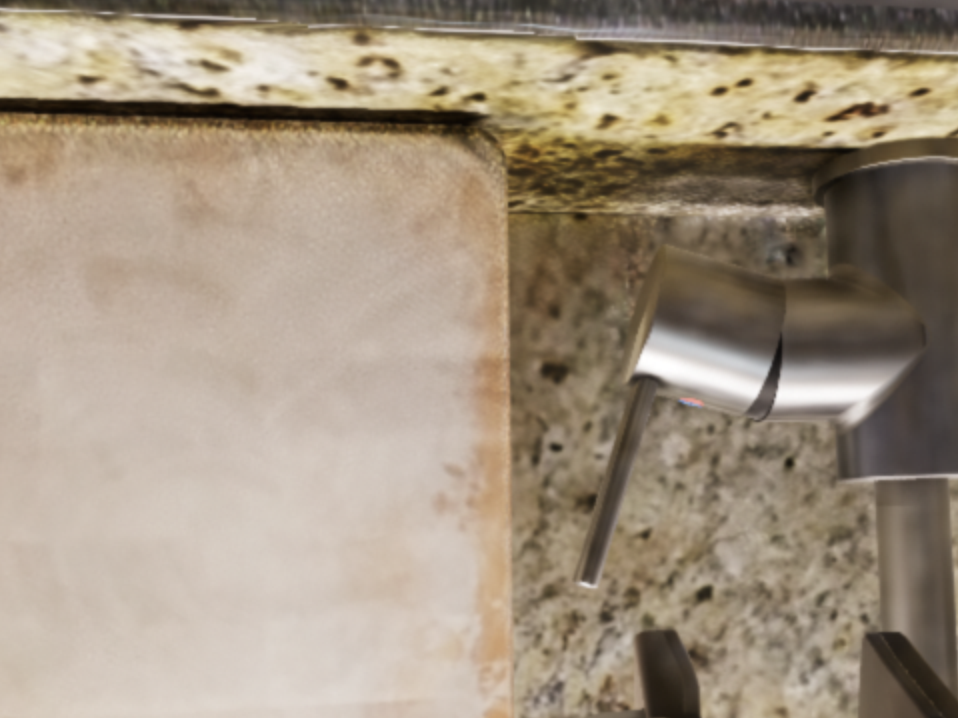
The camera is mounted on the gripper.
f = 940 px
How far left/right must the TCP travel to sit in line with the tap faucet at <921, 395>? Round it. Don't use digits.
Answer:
Seven centimetres right
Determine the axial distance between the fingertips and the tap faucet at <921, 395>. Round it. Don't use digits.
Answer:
Fourteen centimetres
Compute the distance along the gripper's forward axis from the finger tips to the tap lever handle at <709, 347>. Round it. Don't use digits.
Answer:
Thirteen centimetres
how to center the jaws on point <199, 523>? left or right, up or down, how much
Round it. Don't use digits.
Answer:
Fourteen centimetres left / zero centimetres up
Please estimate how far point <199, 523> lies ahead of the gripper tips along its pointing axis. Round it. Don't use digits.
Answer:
Nine centimetres
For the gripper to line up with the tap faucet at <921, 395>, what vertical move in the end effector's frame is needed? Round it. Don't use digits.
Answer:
Three centimetres up
